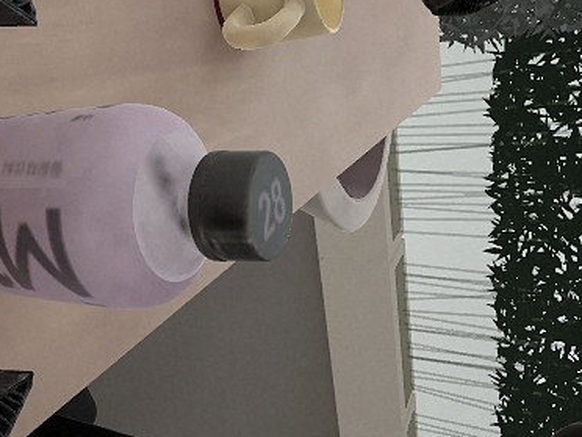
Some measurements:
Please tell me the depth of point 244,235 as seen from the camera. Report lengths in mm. 130 mm
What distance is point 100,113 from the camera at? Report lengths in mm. 141 mm
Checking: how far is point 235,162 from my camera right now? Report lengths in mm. 134 mm
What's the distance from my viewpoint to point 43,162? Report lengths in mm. 135 mm
